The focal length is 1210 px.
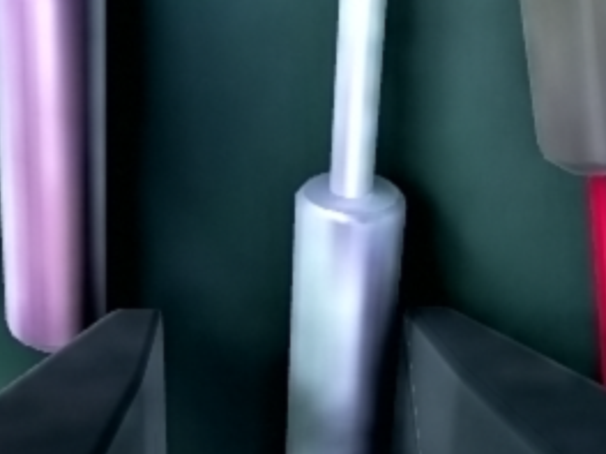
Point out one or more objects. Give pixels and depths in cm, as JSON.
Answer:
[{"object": "cylindrical component", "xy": [358, 289], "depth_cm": 6.5}]

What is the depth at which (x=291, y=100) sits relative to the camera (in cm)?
6.7

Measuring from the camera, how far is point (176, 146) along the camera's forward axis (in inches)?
2.75

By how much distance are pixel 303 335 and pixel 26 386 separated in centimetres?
2.1

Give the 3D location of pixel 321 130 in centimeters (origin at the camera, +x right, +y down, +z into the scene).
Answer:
(0.1, -0.5, 6.8)

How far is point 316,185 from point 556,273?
0.049 ft

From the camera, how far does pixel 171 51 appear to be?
67mm

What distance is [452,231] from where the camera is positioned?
70mm

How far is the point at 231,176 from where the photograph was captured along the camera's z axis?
7.0 centimetres

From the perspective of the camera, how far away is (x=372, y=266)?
0.065m

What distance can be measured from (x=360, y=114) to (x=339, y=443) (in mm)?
20

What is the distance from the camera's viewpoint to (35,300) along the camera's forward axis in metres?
0.069

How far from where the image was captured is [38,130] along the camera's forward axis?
64mm

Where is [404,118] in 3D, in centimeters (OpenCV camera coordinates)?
(0.5, -0.6, 6.7)
